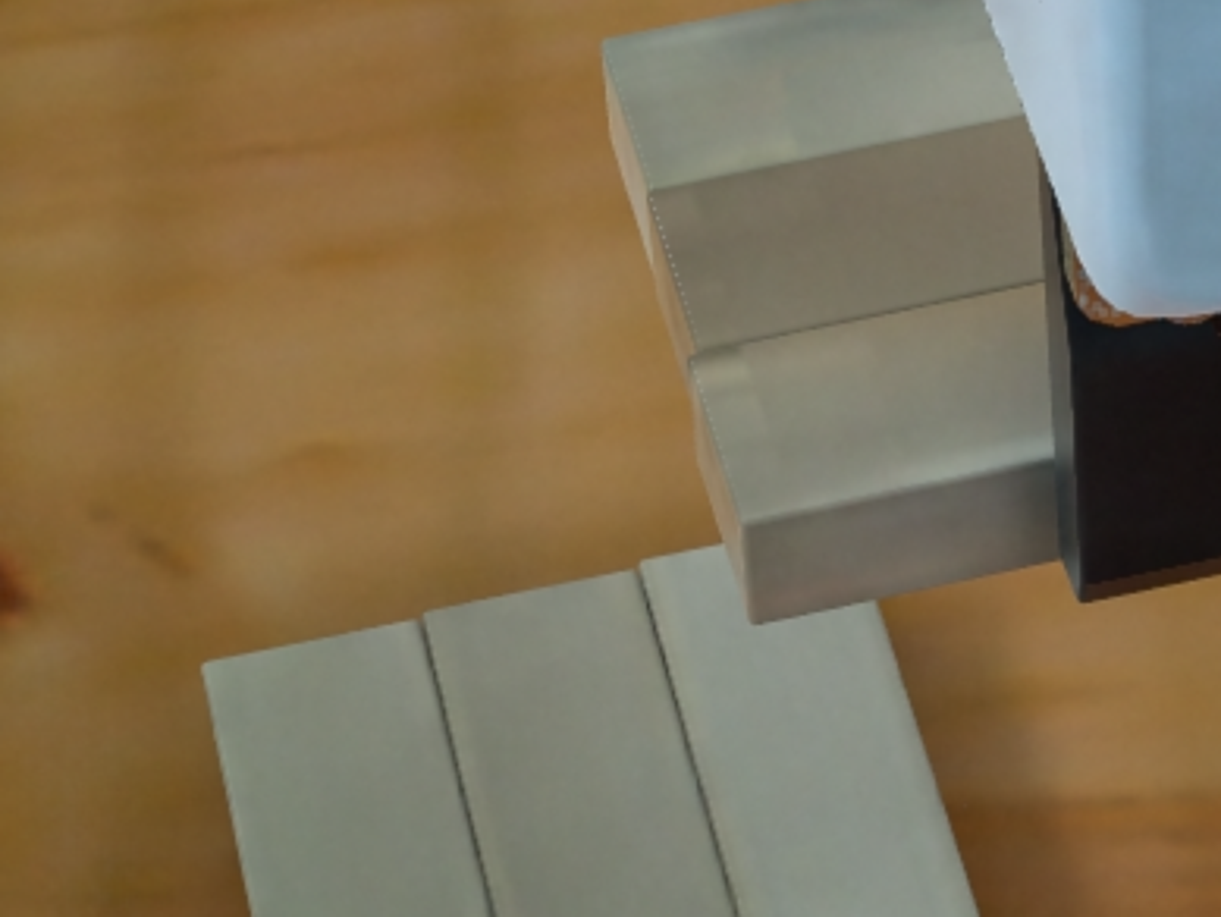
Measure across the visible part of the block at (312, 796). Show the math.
True span ≈ 2.4 cm
Edges: (229, 813), (454, 767)
Apparent span = sqrt((454 - 229)^2 + (813 - 767)^2) = 230 px
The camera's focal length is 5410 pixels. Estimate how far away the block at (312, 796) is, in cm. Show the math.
Distance = focal length * true span / apparent span = 5410 * 2.4 / 230 = 56.5 cm
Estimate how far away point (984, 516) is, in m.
0.516
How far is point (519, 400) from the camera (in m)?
0.634
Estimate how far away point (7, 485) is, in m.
0.626
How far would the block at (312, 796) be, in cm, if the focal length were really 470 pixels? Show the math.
Distance = focal length * true span / apparent span = 470 * 2.4 / 230 = 4.9 cm
